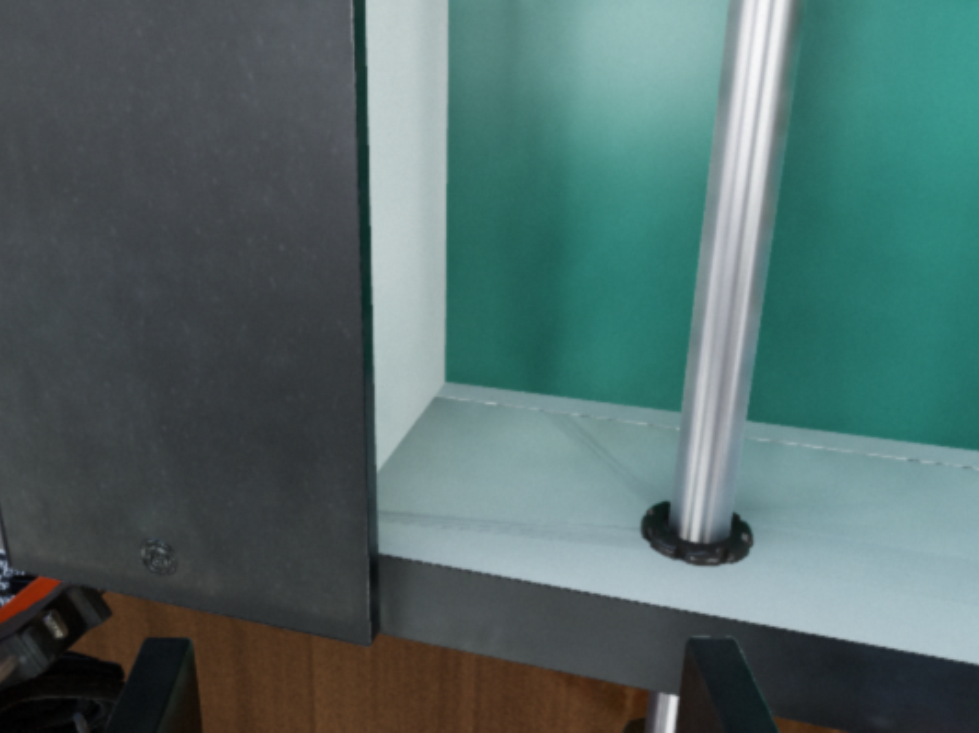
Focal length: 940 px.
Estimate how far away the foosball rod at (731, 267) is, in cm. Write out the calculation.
Real size ≈ 1.6 cm
Endpoints: (698, 263), (767, 272)
Size in pixels = √((767 - 698)² + (272 - 263)²) = 70 px
Distance = focal length × real size / size in pixels = 940 × 1.6 / 70 = 21.5 cm
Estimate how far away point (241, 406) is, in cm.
23.0
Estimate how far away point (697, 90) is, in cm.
28.0
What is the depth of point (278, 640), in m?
1.431
